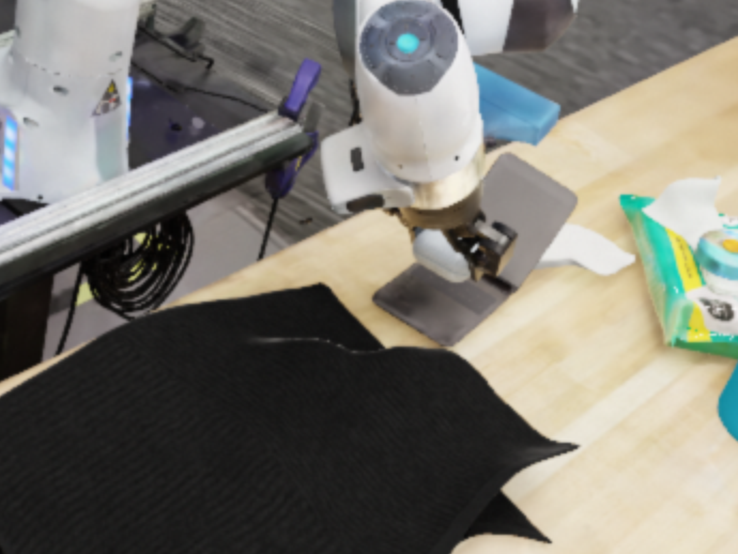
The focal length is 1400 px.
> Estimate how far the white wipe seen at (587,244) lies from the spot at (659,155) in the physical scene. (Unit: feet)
1.0 feet
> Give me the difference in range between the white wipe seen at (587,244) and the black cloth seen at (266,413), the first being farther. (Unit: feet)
0.9 feet
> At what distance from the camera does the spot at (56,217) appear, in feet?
4.3 feet
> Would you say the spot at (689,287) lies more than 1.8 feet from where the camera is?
Yes
